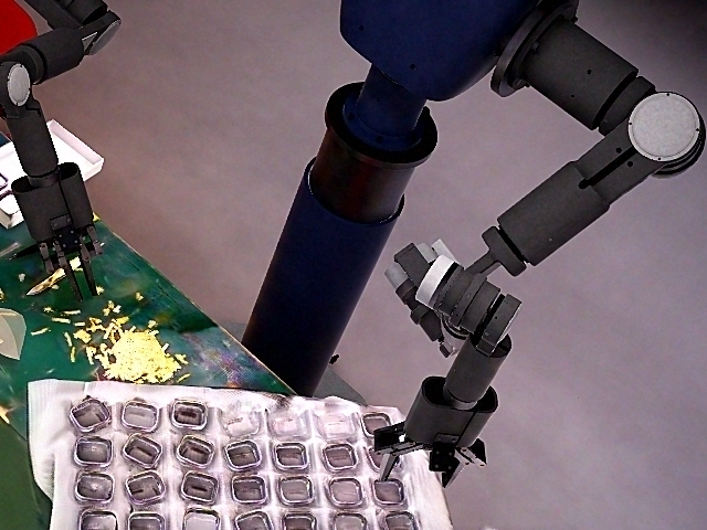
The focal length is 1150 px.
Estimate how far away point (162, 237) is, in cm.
280.9
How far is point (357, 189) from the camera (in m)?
1.852
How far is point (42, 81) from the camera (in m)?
1.541
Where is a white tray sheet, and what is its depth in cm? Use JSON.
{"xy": [320, 420], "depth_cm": 168.6}
